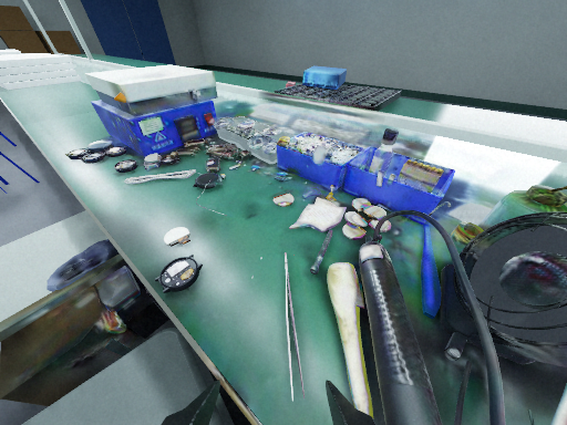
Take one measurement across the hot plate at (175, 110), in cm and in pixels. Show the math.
Actual size: about 29.1 cm
Edges: (98, 116), (213, 105)
Size in the image = sqrt((213 - 98)^2 + (116 - 105)^2) = 116 px
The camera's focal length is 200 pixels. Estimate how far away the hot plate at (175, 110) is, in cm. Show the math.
Distance = focal length * actual size / size in the image = 200 * 29.1 / 116 = 50.2 cm
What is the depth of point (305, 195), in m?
0.36
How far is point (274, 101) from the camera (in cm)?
85.6
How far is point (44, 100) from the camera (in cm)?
87.5
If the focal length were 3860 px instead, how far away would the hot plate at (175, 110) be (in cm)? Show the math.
Distance = focal length * actual size / size in the image = 3860 * 29.1 / 116 = 968.3 cm
